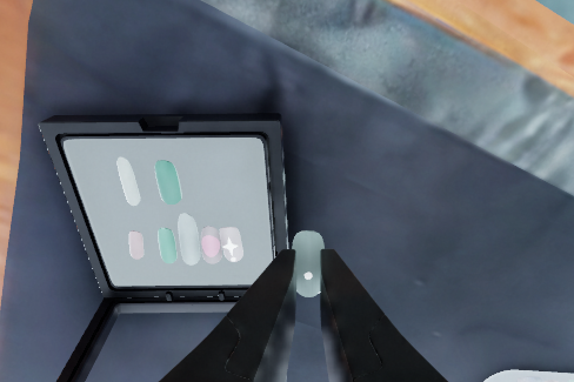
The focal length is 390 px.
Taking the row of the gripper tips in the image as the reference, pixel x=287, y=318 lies below it.
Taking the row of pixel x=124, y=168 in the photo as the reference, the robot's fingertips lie below it.
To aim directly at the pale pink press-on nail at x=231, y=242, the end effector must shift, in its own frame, down.
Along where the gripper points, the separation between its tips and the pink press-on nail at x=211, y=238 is 51 mm.
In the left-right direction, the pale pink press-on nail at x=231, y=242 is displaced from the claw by 35 mm left.
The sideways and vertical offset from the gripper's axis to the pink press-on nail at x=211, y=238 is 44 mm left and 26 mm down.
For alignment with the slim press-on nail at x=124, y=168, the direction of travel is left.
